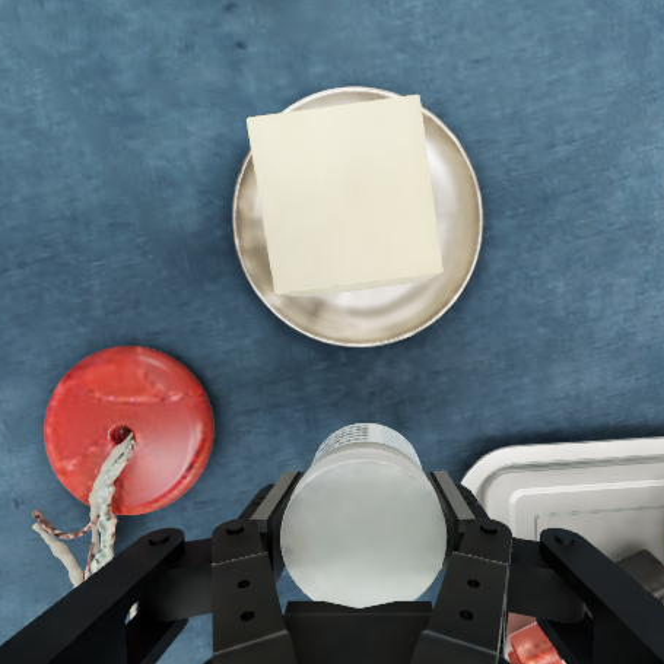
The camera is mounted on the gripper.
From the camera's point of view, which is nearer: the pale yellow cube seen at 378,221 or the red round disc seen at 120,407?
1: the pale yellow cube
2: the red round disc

1

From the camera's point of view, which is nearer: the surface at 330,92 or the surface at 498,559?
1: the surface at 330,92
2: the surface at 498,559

2

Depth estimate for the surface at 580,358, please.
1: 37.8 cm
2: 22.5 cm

2

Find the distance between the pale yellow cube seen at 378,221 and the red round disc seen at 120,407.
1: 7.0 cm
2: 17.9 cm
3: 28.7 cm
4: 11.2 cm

2

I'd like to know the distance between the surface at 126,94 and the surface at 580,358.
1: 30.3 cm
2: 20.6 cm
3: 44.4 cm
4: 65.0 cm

1

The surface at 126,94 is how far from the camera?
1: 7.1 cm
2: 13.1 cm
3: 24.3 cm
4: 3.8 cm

3

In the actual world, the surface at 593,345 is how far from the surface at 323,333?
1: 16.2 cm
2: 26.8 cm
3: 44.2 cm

1

